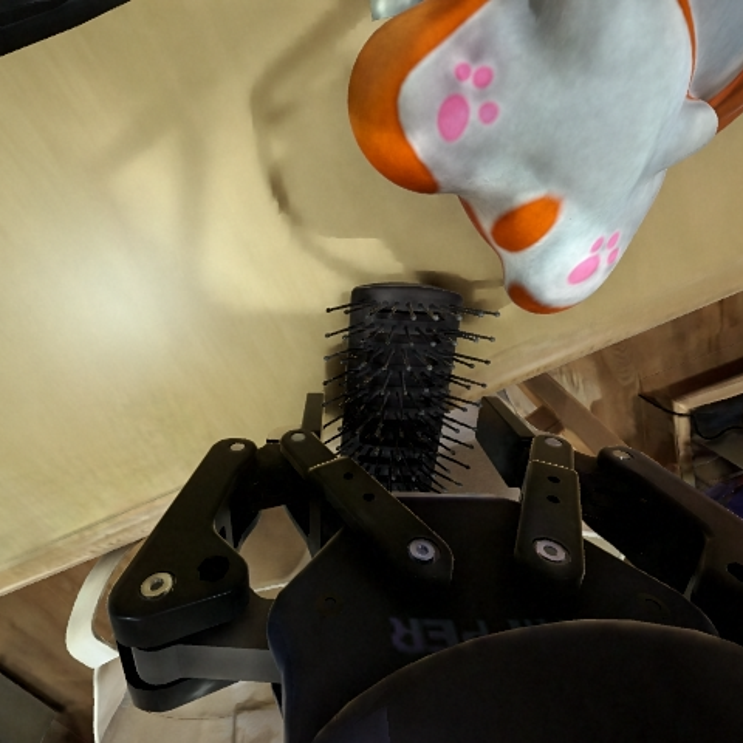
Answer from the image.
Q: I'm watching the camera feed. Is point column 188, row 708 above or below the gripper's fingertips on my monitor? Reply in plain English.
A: In the image, point column 188, row 708 is below the gripper's fingertips.
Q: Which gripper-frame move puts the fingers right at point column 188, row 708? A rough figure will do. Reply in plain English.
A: Head 0.14 m left, 0.26 m down and 0.02 m forward.
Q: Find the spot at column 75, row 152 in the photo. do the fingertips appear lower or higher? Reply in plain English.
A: The fingertips are lower in the photo.
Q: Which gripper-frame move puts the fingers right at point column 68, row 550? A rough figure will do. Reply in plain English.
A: Head 0.18 m left, 0.09 m down and 0.01 m forward.
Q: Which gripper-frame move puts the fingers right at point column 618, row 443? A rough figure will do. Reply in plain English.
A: Head 0.27 m right, 0.13 m down and 0.18 m forward.
